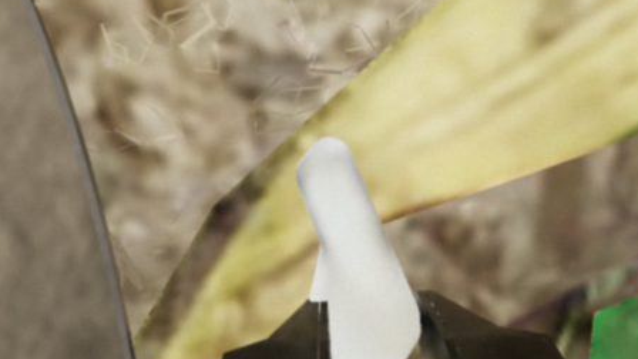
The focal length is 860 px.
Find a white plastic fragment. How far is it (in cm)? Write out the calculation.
Location: (385, 331)
Edge pixels: (311, 282), (398, 262)
Size in the image = √((398 − 311)² + (282 − 262)²) = 89 px
Physical size ≈ 1.3 cm
Depth = focal length × physical size / size in the image = 860 × 1.3 / 89 = 12.6 cm
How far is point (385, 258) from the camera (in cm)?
12.7
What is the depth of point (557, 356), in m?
0.10
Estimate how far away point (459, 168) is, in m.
0.19
